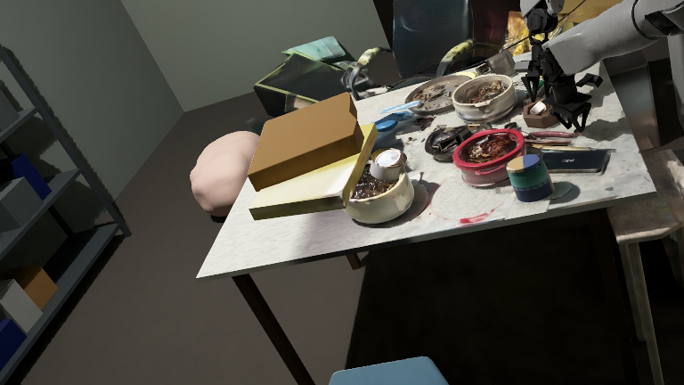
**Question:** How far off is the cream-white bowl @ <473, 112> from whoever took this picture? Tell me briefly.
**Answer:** It's about 6.2 ft away.

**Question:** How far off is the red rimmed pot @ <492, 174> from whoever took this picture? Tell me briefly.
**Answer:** It's about 5.3 ft away.

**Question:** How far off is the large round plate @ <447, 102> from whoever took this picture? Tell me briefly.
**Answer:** It's about 7.0 ft away.

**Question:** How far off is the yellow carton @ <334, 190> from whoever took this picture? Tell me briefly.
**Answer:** It's about 5.4 ft away.

